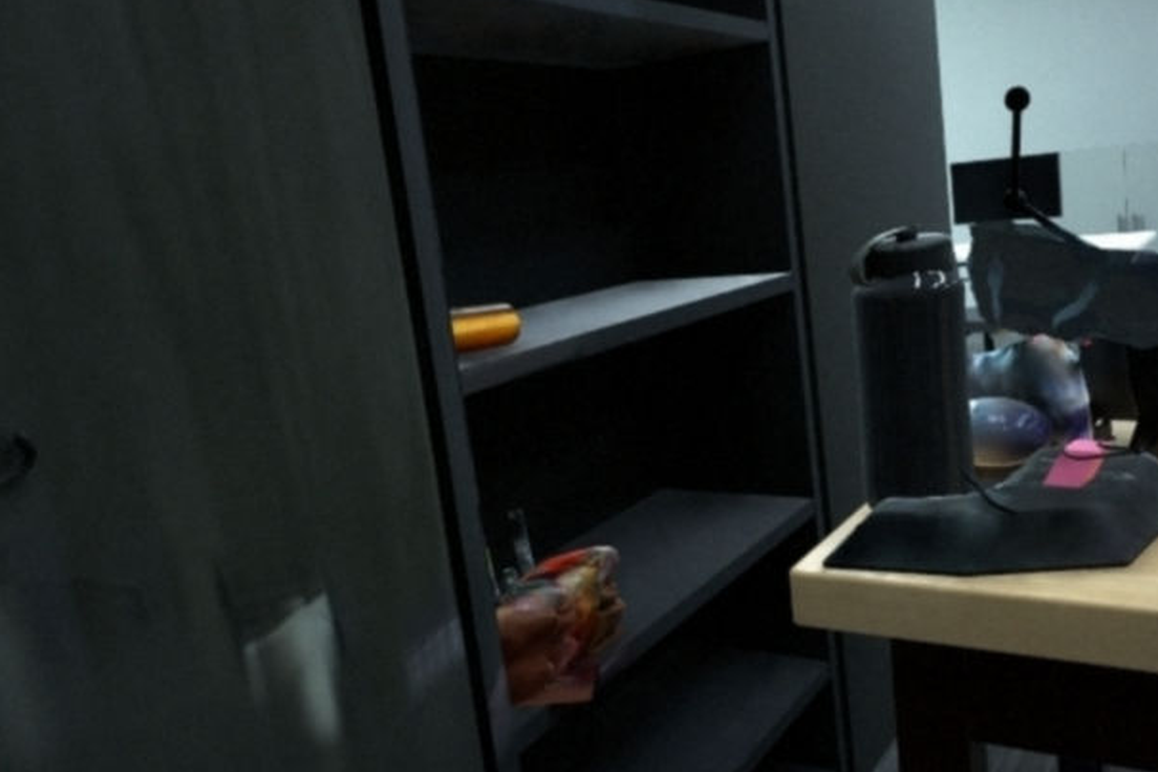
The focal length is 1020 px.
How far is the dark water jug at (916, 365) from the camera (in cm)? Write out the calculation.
True size ≈ 8.1 cm
Opposite edges: (856, 370), (966, 362)
Apparent size = sqrt((966 - 856)^2 + (370 - 362)^2) = 110 px
Distance from the camera = focal length * true size / apparent size = 1020 * 8.1 / 110 = 75.1 cm
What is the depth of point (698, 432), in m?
2.017
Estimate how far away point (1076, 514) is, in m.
0.657
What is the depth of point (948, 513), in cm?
67.7
